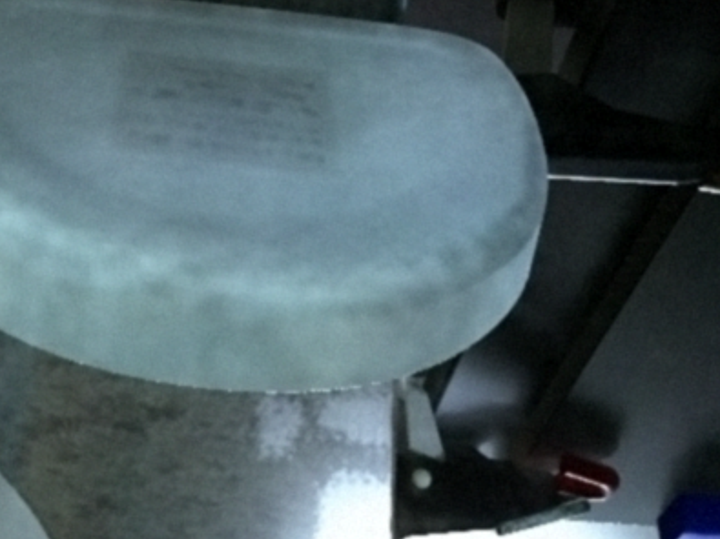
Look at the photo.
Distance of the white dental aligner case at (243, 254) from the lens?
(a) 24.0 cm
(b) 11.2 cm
b
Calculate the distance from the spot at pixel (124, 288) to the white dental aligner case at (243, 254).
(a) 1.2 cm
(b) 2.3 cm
a
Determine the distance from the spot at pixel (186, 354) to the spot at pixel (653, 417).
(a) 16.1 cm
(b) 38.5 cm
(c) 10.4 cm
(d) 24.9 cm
b
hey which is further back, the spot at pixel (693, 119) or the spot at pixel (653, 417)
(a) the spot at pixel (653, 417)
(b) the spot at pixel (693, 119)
a
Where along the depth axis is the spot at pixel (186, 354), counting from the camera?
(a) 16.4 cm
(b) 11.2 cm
b
